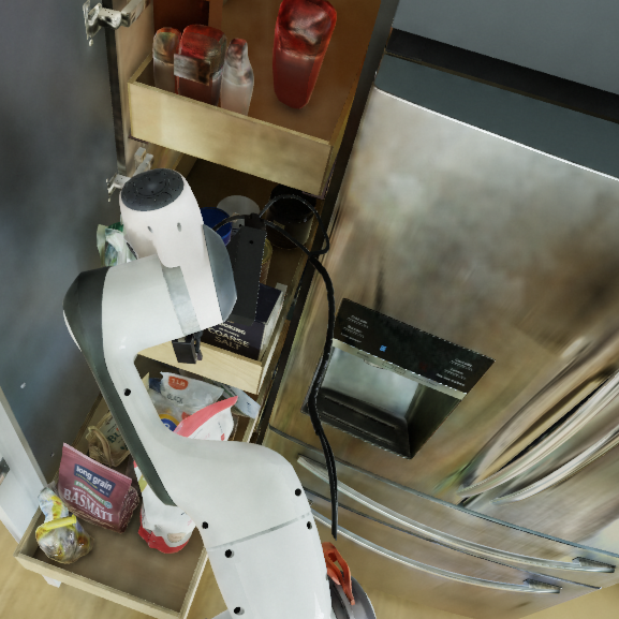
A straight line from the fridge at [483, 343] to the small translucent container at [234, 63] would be 56 cm long.
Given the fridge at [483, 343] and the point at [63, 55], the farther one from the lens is the fridge at [483, 343].
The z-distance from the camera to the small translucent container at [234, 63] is 93 cm.
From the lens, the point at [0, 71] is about 65 cm away.
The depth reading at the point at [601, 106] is 75 cm.
